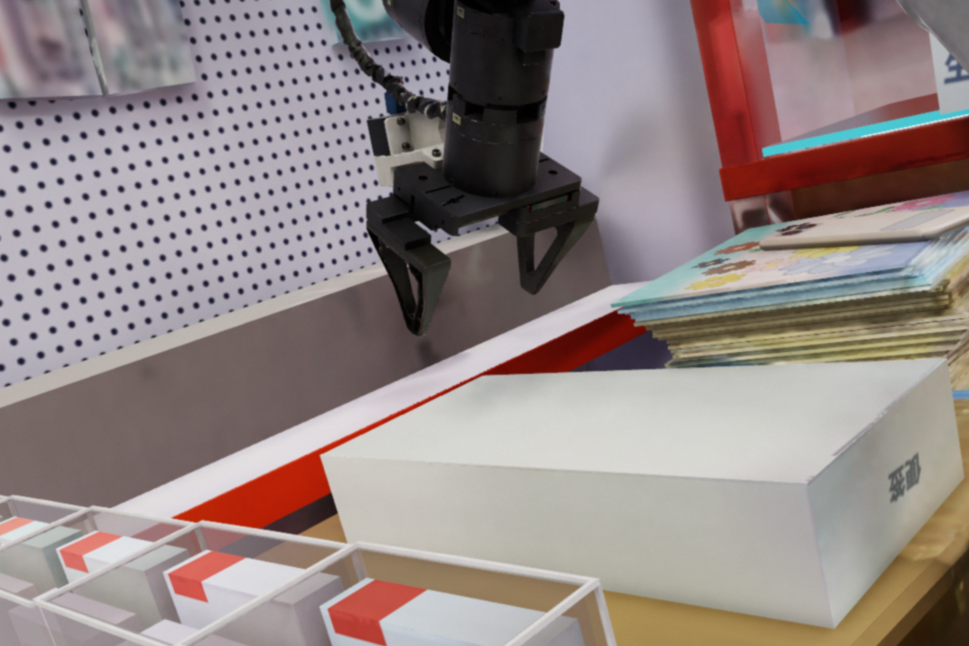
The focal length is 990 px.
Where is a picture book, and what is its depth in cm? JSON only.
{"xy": [744, 258], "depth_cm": 79.0}
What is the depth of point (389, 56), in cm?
108.6
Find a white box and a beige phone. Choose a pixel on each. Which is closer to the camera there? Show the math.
White box: pixel (807, 440), depth: about 42.0 cm
Beige phone: pixel (937, 220), depth: about 67.6 cm
Depths: 42.0 < 67.6
Closer to the camera: white box
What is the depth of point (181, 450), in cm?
76.6
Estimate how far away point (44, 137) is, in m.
0.83
